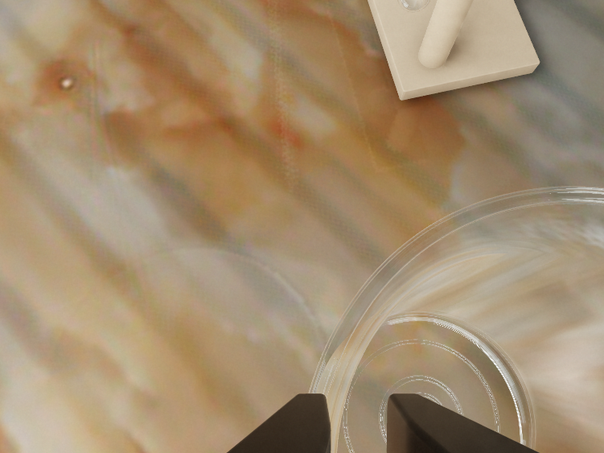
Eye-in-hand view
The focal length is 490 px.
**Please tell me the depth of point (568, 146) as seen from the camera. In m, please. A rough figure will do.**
about 0.22 m

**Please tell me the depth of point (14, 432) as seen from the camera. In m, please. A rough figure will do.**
about 0.19 m

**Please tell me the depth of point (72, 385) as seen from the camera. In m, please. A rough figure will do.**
about 0.19 m

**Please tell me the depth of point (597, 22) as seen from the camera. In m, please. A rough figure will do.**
about 0.24 m

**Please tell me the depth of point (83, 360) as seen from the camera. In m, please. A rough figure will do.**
about 0.19 m

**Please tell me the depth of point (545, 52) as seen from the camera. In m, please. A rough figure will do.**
about 0.23 m

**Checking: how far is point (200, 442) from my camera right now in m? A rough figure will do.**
about 0.18 m

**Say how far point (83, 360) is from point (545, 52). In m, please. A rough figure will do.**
about 0.25 m

